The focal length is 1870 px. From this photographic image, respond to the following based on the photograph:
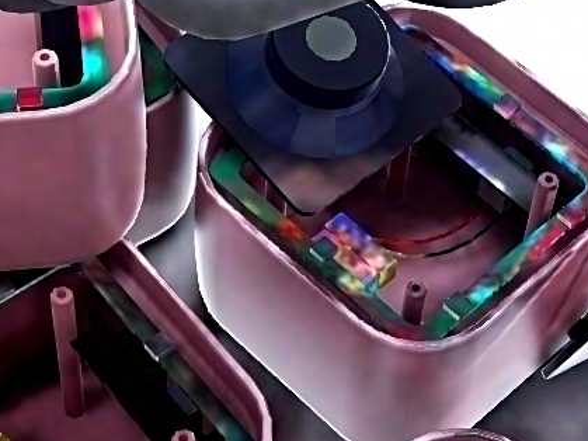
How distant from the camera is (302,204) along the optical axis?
425mm

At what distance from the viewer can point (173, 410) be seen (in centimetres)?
41.7

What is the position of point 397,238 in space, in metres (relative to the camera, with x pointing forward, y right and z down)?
(0.488, 0.027, 0.005)

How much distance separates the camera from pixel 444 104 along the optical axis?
444mm

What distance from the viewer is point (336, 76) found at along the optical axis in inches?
16.57

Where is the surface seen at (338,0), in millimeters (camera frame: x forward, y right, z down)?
(229, 5, -27)

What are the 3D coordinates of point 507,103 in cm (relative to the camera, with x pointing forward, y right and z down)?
(45.0, 5.1, -2.8)

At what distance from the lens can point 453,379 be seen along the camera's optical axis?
418 millimetres

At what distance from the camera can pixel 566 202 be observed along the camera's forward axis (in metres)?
0.454

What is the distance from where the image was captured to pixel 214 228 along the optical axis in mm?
434

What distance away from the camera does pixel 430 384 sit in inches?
16.40

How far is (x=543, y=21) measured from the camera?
1.762ft
